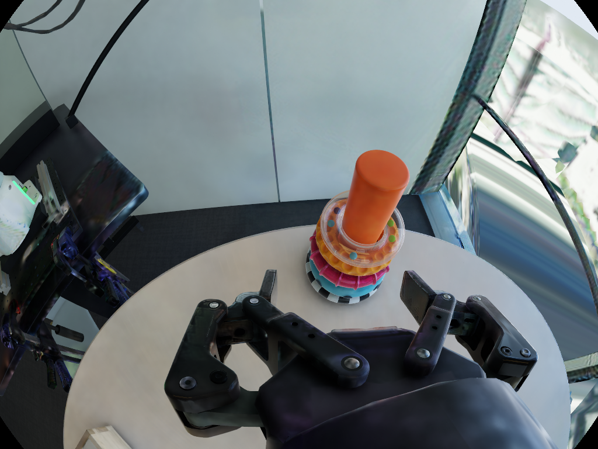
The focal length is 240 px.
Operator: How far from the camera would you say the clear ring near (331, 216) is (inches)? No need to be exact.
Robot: 9 in
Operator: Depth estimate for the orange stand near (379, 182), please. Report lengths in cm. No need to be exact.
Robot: 15 cm
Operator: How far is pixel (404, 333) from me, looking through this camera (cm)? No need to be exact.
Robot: 9 cm
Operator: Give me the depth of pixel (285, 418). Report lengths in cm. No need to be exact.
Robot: 5 cm
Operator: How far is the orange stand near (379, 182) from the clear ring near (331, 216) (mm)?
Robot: 76 mm
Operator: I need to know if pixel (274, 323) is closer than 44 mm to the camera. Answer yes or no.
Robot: No
